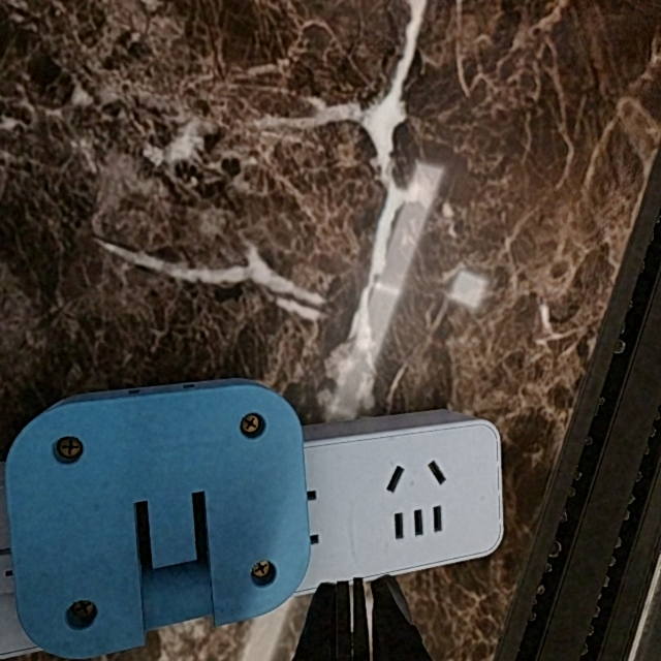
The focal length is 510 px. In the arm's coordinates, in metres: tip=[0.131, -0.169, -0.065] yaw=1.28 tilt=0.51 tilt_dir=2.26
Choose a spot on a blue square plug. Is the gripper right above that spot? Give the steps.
Blue square plug: pixel (169, 530)
Going straight down, the gripper lands at: (305, 524)
Offset right in the image ≈ -0.032 m
Offset up in the image ≈ 0.004 m
Image right, in the arm's axes = (cos(yaw), sin(yaw)) = (cos(1.28), sin(1.28)) = (0.287, 0.958)
Image up, in the arm's axes = (-sin(yaw), cos(yaw)) = (-0.958, 0.287)
Move = offset right × image right + offset up × image up = -0.032 × (0.287, 0.958) + 0.004 × (-0.958, 0.287) = (-0.013, -0.030) m
Goal = tip + move = (0.131, -0.169) + (-0.013, -0.030) = (0.118, -0.199) m
Length of the move = √((-0.013)² + (-0.030)²) = 0.033 m
Lined up (within 0.02 m)? 0.033 ≥ 0.02, so no
